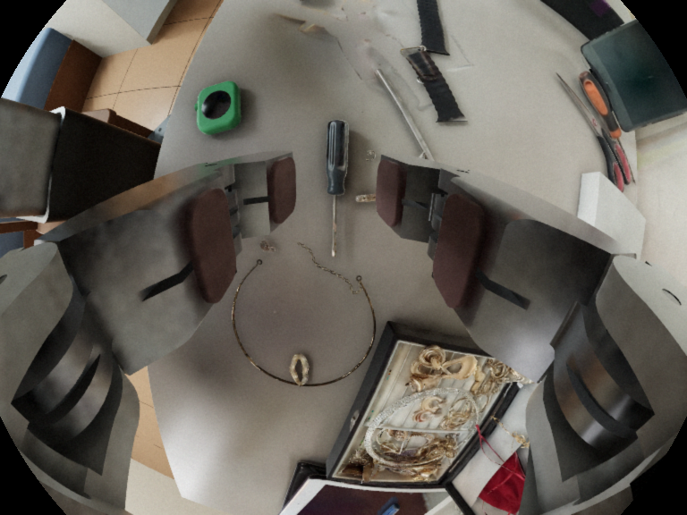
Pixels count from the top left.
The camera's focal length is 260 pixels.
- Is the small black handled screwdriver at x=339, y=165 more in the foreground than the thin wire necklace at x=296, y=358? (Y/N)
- Y.
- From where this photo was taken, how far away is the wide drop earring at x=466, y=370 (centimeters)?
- 21.2 centimeters.
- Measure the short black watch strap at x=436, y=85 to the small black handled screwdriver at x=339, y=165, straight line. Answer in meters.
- 0.124 meters
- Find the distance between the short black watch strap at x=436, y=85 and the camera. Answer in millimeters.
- Around 191 millimeters.
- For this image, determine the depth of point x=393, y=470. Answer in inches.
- Its depth is about 9.4 inches.
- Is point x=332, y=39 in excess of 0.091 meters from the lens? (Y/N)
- Y.
